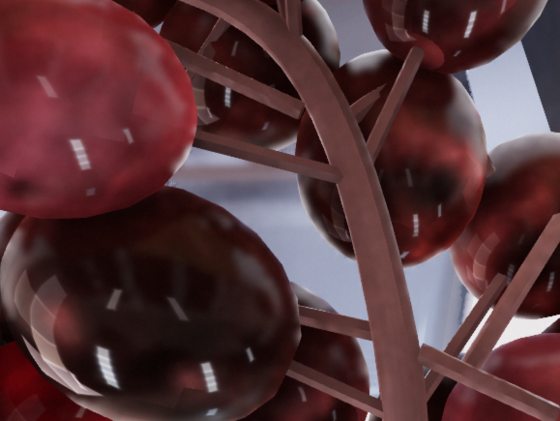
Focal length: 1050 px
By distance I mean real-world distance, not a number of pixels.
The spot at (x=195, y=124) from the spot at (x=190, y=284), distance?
about 0.5 inches
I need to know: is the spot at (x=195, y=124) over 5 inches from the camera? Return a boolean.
false
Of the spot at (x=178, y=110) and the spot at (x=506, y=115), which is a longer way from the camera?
the spot at (x=506, y=115)
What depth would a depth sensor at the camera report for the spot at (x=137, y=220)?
about 3.0 inches
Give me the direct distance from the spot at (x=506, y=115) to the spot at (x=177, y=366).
about 33.6 inches
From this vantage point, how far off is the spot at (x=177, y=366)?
about 2.9 inches
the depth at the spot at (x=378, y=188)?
about 3.3 inches
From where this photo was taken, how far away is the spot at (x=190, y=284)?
about 2.9 inches
